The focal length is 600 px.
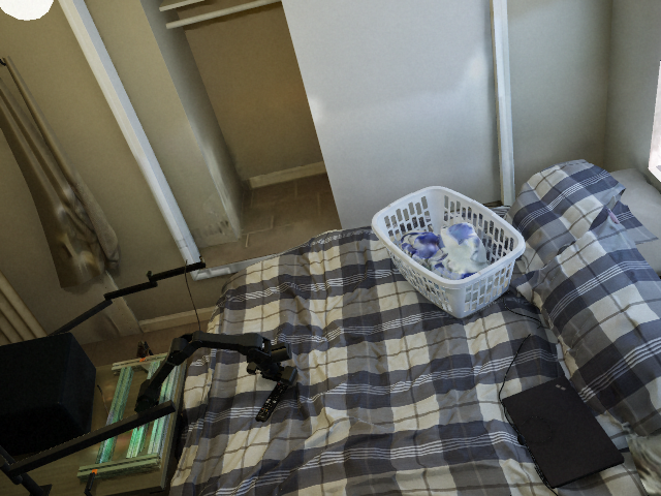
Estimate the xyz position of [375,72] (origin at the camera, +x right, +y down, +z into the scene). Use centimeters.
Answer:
(21.3, -82.8, 282.2)

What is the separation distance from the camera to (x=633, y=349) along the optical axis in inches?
69.00

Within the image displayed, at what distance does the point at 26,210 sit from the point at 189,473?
1851 millimetres

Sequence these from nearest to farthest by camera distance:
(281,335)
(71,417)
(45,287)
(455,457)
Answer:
1. (455,457)
2. (71,417)
3. (281,335)
4. (45,287)

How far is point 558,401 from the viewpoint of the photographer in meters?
1.906

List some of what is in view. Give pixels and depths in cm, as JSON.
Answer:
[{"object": "white laundry basket", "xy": [435, 196], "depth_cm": 258.5}, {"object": "black remote", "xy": [278, 390], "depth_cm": 217.1}]

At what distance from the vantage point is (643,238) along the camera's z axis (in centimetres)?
209.0

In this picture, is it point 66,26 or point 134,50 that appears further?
point 134,50

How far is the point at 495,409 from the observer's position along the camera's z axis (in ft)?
6.399

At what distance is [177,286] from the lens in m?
3.492

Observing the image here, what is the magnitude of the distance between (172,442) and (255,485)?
43.1cm

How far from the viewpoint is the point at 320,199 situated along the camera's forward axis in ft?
12.180

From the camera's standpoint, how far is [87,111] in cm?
281.6

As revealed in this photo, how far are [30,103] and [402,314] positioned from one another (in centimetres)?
191.9

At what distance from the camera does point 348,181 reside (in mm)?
3174

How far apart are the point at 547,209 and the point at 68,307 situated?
272.6cm

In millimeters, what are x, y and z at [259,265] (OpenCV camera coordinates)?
(-328, 79, 2767)

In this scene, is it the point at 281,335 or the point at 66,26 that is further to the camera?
the point at 66,26
